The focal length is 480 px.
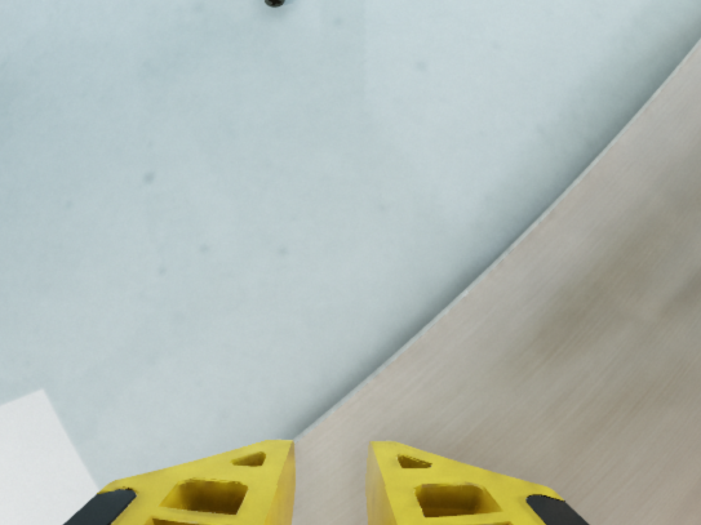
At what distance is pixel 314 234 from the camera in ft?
0.50

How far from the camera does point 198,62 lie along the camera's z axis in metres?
0.16

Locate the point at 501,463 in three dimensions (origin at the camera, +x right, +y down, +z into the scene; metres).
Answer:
(0.043, 0.057, 0.123)

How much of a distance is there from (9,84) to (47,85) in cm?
2.4

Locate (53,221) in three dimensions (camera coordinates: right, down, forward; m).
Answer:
(-0.109, -0.015, 0.152)

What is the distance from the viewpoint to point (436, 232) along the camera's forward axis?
151 millimetres

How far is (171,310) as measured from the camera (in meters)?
0.15

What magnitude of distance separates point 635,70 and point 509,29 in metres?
0.06

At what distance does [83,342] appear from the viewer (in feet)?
0.48

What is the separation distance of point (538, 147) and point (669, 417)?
100mm

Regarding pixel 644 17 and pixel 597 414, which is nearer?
pixel 597 414

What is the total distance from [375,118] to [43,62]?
0.14m

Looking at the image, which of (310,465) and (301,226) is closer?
(310,465)

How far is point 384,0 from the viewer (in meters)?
0.17

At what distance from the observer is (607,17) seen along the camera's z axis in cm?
16.6

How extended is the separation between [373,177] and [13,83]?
0.16 m

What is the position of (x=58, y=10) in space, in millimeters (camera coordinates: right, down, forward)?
(-131, -114, 168)

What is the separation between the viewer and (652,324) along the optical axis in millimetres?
129

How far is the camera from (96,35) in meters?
0.17

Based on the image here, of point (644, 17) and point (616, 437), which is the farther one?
point (644, 17)

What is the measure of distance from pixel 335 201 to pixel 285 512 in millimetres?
99
